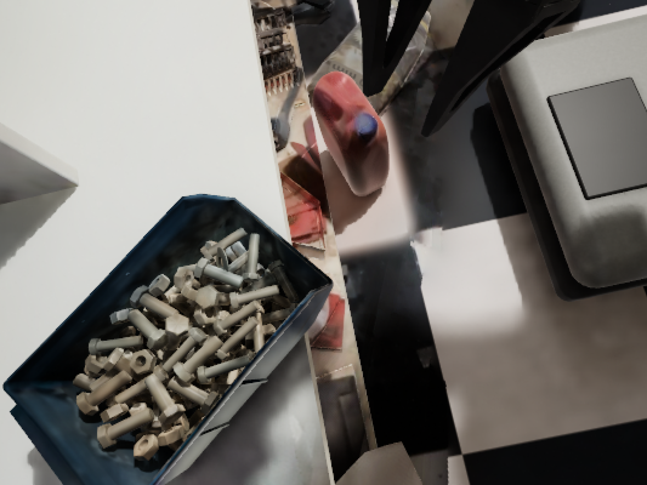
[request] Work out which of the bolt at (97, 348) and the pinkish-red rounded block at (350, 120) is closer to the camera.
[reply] It looks like the bolt is nearer.
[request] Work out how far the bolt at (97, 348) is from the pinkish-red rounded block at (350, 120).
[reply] Close to 576 mm.
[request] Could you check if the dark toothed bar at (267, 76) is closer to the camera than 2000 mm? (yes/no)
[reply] yes
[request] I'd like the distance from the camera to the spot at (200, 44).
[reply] That's 411 mm.
